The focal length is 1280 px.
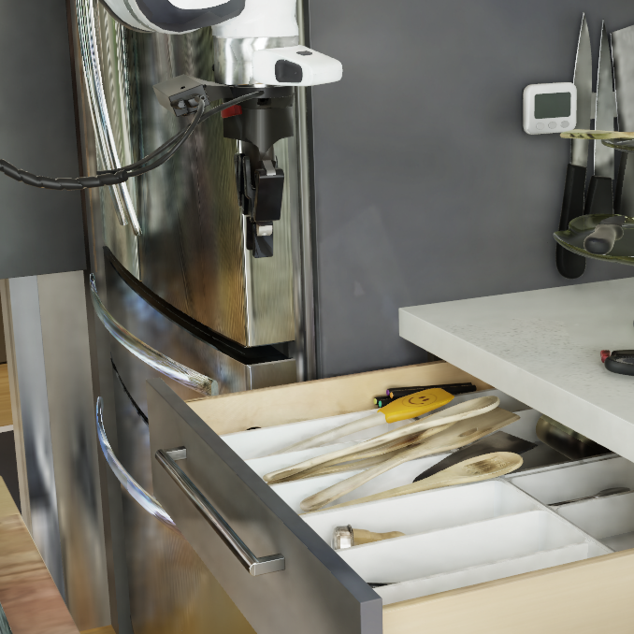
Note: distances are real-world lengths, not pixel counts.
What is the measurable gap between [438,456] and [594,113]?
0.57m

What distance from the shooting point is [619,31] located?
174.9cm

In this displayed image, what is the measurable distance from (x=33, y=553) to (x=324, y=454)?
0.35m

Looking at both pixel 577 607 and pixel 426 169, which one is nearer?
pixel 577 607

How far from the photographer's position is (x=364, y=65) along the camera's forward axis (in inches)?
64.09

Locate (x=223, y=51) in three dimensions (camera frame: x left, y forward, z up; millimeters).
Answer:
(95, 1295, 267)

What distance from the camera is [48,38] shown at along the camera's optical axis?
2.43 metres

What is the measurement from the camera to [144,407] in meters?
2.17

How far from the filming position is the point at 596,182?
5.834ft

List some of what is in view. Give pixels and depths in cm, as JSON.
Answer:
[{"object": "wooden stirring spoon", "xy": [454, 412], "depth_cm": 154.2}, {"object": "kitchen utensil", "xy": [430, 398], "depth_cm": 164.4}, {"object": "wooden utensil", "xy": [427, 445], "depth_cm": 149.8}]

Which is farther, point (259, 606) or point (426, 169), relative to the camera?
point (426, 169)

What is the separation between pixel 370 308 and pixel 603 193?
37.4 centimetres

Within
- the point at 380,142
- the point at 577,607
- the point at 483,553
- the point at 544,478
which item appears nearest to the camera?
the point at 577,607

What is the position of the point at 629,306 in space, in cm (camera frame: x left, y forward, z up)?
(-41.4, 169.2, 1.4)

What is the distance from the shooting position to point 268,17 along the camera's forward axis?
127.9 centimetres

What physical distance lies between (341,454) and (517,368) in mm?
230

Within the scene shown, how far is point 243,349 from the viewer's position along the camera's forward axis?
1764mm

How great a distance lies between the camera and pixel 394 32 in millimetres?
1633
